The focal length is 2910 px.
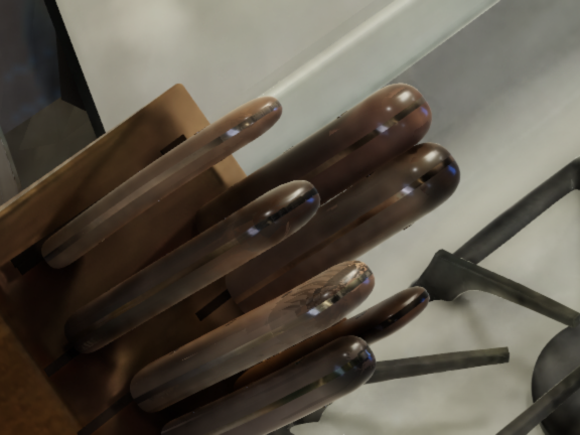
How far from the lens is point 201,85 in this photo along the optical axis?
1200mm

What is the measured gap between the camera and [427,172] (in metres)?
0.950

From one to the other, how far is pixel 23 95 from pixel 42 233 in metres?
0.281

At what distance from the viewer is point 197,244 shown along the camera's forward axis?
928 millimetres

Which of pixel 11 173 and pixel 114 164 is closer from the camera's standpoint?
pixel 114 164

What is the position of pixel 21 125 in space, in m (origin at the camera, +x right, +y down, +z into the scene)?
(-0.123, -0.042, 1.331)

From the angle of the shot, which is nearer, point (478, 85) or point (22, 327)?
point (22, 327)

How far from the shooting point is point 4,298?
991mm

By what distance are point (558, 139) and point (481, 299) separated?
5.13 inches

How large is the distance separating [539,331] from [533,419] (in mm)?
108

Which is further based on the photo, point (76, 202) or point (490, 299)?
point (490, 299)

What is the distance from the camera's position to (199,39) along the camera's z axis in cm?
119.7

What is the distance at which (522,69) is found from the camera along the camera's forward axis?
144.4 centimetres

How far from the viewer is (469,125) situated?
1421 mm

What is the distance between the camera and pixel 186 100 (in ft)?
3.465

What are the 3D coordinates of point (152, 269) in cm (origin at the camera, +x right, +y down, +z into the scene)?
(-4.5, 1.7, 95.1)

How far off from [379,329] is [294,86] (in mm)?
298
